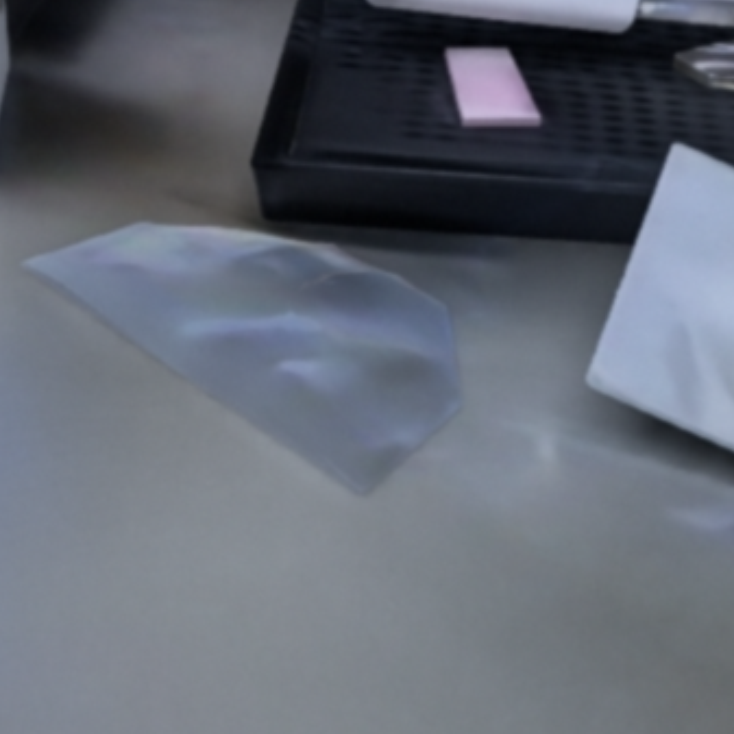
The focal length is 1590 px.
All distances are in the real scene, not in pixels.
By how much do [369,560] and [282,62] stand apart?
24.1 centimetres

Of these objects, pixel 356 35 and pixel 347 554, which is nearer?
pixel 347 554

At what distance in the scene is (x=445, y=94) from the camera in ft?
1.83

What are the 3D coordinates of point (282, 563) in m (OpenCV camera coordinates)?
(-0.021, 0.049, 0.397)

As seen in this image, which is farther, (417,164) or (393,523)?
(417,164)

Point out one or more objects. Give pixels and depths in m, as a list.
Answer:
- translucent plastic bag (312, 308): 0.473 m

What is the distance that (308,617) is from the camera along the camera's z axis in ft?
1.25

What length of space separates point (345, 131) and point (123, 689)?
23.5 centimetres

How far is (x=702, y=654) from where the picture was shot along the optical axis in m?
0.38

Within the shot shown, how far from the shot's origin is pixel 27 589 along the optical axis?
38.4 centimetres

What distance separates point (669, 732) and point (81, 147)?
1.013 feet

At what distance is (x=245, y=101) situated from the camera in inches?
23.52

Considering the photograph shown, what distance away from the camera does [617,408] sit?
0.46m

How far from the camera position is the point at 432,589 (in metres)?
0.39

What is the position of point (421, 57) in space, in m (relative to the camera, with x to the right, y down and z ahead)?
(0.020, -0.114, 0.582)

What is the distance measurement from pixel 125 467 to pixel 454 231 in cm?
15.7

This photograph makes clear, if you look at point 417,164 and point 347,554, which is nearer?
point 347,554

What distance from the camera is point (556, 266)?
0.52 m
